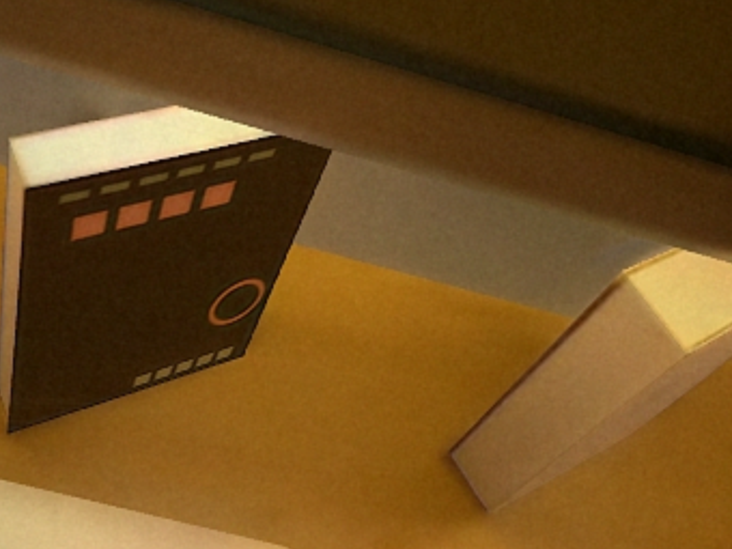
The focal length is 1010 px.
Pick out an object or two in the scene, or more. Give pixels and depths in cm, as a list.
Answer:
- cream book (677, 304): 46.0 cm
- dark brown book (93, 259): 45.1 cm

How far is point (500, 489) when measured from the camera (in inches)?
23.59

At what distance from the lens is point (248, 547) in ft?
1.435

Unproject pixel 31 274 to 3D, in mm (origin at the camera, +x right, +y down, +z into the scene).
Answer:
(-148, 0, 436)

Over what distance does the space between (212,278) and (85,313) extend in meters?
0.070

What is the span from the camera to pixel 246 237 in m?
0.507

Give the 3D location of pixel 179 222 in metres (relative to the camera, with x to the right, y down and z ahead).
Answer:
(-0.087, -0.024, 0.463)

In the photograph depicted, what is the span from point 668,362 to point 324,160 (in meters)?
0.183

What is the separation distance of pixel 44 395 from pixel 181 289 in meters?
0.100

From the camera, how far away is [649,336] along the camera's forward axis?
0.460 metres

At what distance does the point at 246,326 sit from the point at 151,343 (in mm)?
65

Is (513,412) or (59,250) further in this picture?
(513,412)

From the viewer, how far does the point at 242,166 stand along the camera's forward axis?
45.1 cm

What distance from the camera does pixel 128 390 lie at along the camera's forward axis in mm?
586

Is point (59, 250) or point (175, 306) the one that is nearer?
point (59, 250)

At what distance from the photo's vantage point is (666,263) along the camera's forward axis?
473 millimetres

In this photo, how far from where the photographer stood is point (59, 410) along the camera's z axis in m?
0.561
